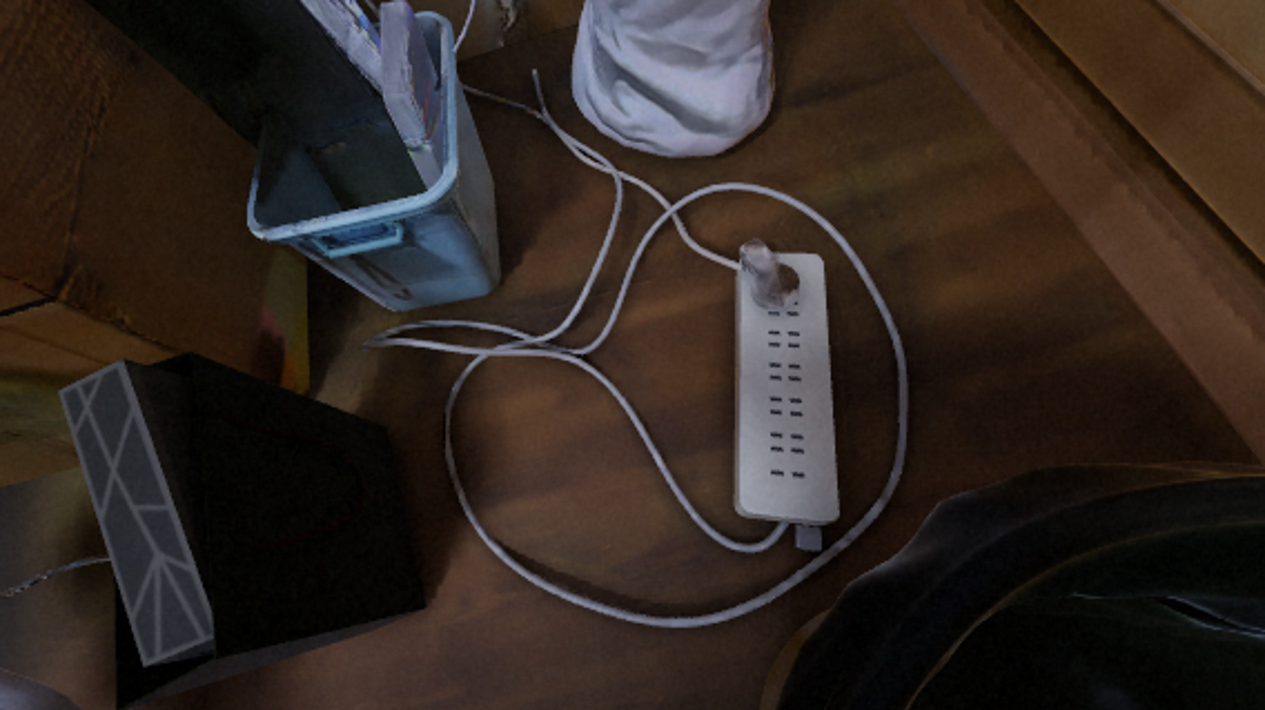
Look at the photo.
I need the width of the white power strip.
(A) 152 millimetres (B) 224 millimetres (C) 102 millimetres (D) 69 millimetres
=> D
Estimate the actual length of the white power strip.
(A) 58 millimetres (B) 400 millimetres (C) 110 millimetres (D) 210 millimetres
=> D
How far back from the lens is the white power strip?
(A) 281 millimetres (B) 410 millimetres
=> B
